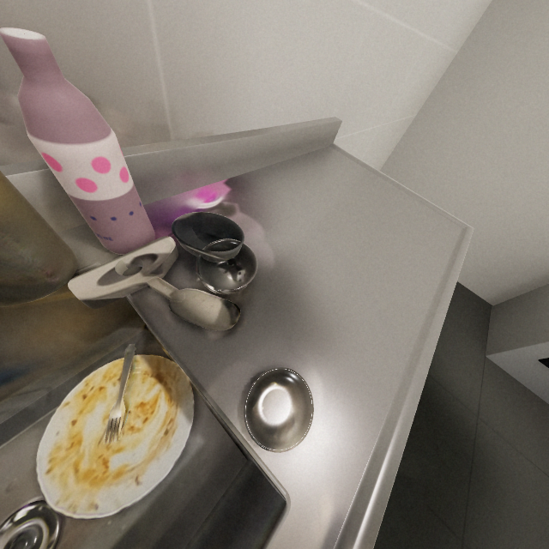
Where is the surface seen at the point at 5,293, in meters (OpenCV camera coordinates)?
(-0.297, 0.021, 0.222)

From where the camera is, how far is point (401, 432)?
0.259 meters

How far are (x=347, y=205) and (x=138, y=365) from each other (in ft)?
2.118

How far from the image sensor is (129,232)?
0.289 meters

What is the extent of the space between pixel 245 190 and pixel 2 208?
383mm

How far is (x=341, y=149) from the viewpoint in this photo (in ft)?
2.475

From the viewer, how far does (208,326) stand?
278 millimetres

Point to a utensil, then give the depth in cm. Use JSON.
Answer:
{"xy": [186, 307], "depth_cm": 28.3}

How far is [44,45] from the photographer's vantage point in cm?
15.9

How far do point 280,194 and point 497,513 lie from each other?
174.6 cm

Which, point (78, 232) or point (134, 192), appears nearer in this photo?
point (134, 192)

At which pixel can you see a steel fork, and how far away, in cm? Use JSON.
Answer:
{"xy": [116, 410], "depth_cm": 39.3}

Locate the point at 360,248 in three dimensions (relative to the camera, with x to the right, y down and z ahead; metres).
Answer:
(0.198, -0.060, 0.462)

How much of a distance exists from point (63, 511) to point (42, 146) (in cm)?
50.7

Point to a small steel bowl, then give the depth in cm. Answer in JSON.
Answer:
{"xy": [215, 278], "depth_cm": 33.0}

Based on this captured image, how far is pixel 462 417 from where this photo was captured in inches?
46.15

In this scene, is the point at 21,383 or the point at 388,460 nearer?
the point at 388,460

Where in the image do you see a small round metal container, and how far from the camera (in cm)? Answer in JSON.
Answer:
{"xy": [269, 406], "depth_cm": 24.6}

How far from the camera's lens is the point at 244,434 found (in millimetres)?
229

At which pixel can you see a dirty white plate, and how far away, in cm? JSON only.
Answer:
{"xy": [151, 446], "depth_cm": 38.1}

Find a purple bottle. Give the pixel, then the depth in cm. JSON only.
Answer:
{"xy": [81, 148], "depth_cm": 19.6}

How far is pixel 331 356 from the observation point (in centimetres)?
30.3

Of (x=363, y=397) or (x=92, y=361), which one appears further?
(x=92, y=361)
